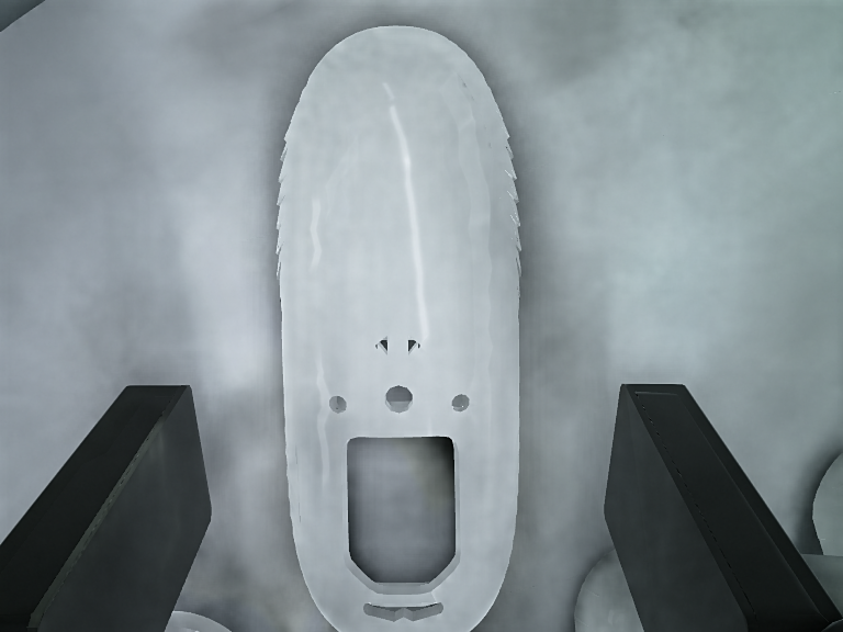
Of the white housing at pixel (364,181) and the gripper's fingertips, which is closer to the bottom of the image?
the gripper's fingertips
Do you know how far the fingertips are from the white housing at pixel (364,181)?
roughly 1.3in
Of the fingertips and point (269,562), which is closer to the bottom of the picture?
point (269,562)
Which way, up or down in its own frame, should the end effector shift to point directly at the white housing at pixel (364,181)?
up
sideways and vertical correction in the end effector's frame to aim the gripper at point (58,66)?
left 2.1in, up 1.8in
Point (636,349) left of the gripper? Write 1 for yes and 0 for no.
0
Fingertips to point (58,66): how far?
roughly 3.0in
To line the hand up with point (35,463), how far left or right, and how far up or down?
left 2.3in, down 0.5in
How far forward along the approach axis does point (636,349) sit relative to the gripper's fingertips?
roughly 0.5in
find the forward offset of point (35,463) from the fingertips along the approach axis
roughly 0.3in
